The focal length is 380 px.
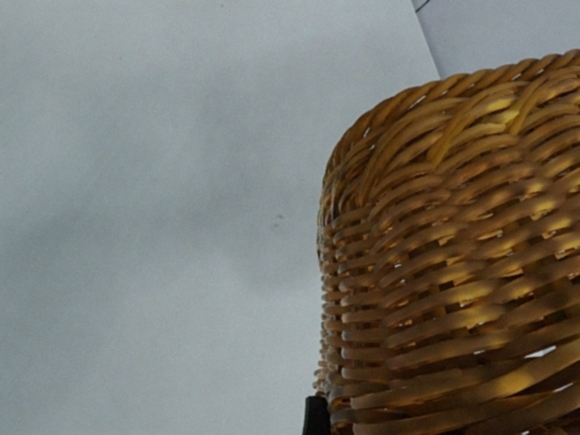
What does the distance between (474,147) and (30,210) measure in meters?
0.272

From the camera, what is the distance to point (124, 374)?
0.258 m

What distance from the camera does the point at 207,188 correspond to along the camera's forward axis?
320 millimetres

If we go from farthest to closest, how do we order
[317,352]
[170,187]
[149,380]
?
[317,352] → [170,187] → [149,380]

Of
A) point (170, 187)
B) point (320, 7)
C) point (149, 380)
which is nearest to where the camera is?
point (149, 380)

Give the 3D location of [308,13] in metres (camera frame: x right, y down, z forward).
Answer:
(0.021, -0.234, 0.431)

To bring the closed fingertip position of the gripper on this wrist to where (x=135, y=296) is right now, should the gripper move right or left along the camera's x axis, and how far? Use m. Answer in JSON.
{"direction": "left", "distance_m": 0.129}

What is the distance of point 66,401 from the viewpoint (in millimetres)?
239

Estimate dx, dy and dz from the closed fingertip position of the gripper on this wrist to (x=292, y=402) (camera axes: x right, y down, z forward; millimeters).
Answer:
(-15, 92, 192)

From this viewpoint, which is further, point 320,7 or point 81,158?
point 320,7

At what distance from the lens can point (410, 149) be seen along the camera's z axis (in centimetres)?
9.9

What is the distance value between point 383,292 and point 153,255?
0.231m

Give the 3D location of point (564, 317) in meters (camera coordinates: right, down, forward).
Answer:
(0.052, 0.019, 0.071)

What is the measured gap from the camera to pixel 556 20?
16.53 inches

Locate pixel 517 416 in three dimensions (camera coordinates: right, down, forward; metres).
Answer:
(0.037, 0.033, 0.061)

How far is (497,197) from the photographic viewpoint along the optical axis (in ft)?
0.274

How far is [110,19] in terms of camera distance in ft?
1.020

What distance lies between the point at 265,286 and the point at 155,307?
0.301ft

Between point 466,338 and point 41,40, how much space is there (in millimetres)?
340

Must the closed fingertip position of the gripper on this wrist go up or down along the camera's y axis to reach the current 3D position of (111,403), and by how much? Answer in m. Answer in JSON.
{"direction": "down", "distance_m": 0.061}

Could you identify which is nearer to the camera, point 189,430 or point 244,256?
point 189,430

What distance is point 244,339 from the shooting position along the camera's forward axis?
1.004ft

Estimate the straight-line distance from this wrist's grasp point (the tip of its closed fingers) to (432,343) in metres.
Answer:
0.060

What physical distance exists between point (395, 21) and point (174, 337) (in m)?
0.485

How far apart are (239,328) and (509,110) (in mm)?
257

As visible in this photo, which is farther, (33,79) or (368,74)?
(368,74)

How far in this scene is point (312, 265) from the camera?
0.355 metres
